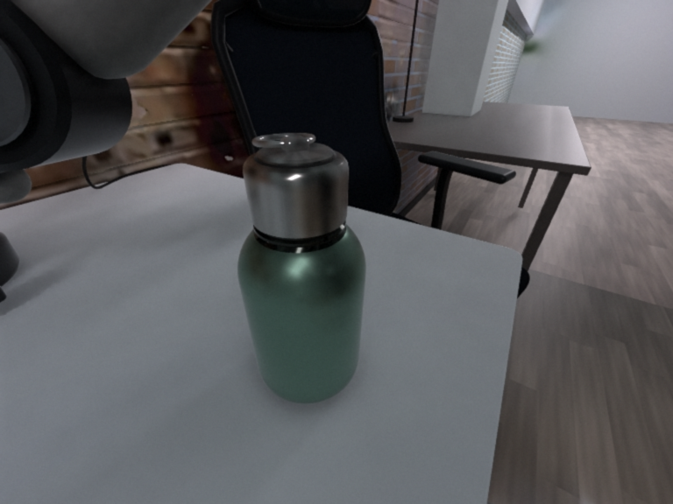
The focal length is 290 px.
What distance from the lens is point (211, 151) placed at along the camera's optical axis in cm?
65.3

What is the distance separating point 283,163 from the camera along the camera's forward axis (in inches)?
4.24

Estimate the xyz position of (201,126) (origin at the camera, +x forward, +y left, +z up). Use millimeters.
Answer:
(615, 286, 266)

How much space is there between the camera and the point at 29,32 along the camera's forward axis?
9.8 centimetres

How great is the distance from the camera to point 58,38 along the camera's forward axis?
0.341 feet

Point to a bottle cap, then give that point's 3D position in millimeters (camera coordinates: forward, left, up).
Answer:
(315, 196), at (110, 8, 21)

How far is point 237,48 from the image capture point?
58.5 cm

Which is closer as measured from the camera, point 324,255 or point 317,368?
point 324,255

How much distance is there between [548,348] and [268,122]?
4.220 ft

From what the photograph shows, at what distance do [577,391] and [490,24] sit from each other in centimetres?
152.4

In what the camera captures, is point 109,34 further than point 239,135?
No

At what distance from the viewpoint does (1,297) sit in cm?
22.1

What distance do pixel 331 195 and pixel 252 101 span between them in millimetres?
614

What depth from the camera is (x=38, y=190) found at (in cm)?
43.1

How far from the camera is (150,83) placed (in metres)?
0.51

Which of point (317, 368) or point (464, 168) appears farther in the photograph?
point (464, 168)

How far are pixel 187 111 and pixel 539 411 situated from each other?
4.224ft

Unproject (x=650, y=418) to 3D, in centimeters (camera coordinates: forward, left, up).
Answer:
(91.9, -99.3, -52.8)
